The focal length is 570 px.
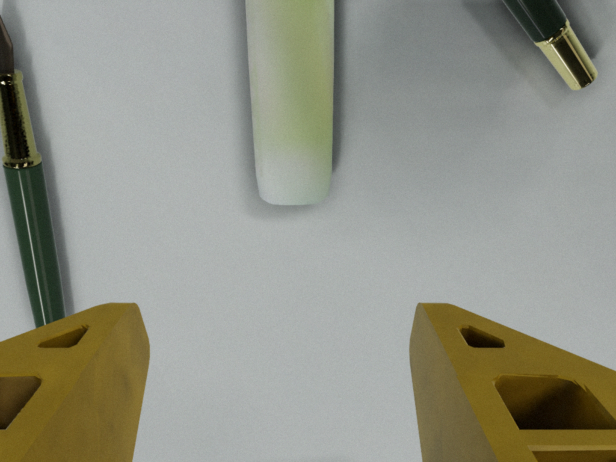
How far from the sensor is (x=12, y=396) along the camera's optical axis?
0.243 ft

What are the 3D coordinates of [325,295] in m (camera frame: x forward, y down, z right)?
(0.218, 0.025, 0.007)

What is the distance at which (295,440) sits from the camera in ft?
0.834

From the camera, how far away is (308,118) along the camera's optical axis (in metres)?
0.171

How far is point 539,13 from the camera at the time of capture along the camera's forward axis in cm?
16.0

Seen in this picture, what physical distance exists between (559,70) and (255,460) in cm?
20.4

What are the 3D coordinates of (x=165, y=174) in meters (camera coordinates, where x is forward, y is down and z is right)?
(0.194, -0.019, -0.049)

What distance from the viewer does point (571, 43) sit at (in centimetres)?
16.5

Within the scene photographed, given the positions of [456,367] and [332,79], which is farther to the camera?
[332,79]

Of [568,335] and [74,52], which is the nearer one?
[74,52]

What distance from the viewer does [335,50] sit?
0.175m

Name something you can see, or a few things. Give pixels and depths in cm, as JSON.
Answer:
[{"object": "dark green fountain pen", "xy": [26, 194], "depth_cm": 18.4}, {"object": "green highlighter", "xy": [305, 52], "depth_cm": 16.1}]

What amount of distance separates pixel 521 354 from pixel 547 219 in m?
0.142

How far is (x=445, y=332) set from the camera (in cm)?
8.0

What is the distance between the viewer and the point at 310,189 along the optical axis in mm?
182

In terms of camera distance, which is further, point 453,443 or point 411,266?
point 411,266

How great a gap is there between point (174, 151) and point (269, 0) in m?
0.061

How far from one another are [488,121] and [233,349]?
0.427 feet
